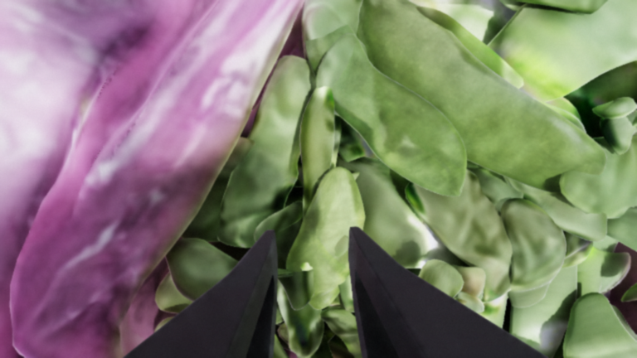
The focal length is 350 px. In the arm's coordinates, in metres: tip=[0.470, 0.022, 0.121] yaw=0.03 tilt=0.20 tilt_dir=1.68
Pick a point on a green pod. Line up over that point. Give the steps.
Green pod: at (316, 249)
Going straight down, the gripper lands at: (311, 212)
Gap right in the image ≈ 0.001 m
Gap up in the image ≈ -0.019 m
Image right, in the arm's axes = (cos(yaw), sin(yaw)) = (cos(0.03), sin(0.03)) = (1.000, 0.030)
Image up, in the arm's axes = (-sin(yaw), cos(yaw)) = (-0.030, 1.000)
Move = gap right · image right + gap up · image up = 0.001 · (1.000, 0.030) + (-0.019) · (-0.030, 1.000) = (0.002, -0.019) m
Goal = tip + move = (0.470, 0.022) + (0.002, -0.019) = (0.472, 0.003) m
Length of the move = √(0.002² + (-0.019)²) = 0.019 m
Lined up already (within 0.02 m)? 0.019 < 0.02, so yes
